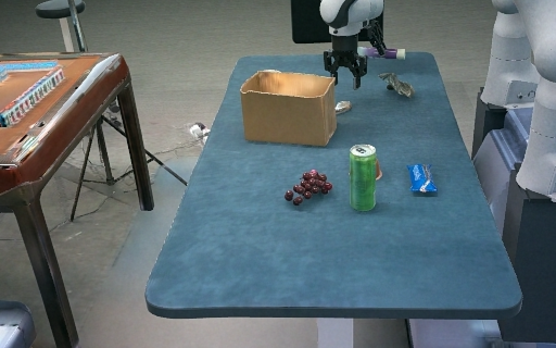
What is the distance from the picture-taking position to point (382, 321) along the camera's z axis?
2.216 m

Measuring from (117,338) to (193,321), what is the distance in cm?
26.5

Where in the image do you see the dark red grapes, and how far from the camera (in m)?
(311, 187), 1.489 m

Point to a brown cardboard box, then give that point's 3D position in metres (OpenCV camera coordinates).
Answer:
(282, 101), at (0.013, -0.191, 1.701)

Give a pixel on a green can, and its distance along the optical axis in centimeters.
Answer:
[366, 162], 139.2 centimeters

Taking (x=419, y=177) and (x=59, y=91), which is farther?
(x=59, y=91)

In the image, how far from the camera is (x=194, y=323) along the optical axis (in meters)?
2.263

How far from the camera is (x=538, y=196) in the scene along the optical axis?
1455 mm

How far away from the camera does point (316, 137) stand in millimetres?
1734

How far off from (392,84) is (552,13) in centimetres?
74.1

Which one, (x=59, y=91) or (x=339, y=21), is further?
(x=59, y=91)

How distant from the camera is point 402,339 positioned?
7.000 feet

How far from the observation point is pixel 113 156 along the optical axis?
3446mm

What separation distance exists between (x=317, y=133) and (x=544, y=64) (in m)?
0.624

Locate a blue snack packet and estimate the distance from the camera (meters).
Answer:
(419, 173), 1.519 meters

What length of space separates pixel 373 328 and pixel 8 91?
4.989 feet

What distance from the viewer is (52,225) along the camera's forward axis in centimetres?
287.7

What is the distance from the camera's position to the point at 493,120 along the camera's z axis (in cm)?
191.4

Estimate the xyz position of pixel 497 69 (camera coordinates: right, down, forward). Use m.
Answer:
(0.639, -0.304, 1.869)

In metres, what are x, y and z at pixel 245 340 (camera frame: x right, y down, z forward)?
(-0.108, 0.563, 2.173)

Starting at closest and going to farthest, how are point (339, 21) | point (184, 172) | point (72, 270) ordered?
point (339, 21) < point (72, 270) < point (184, 172)
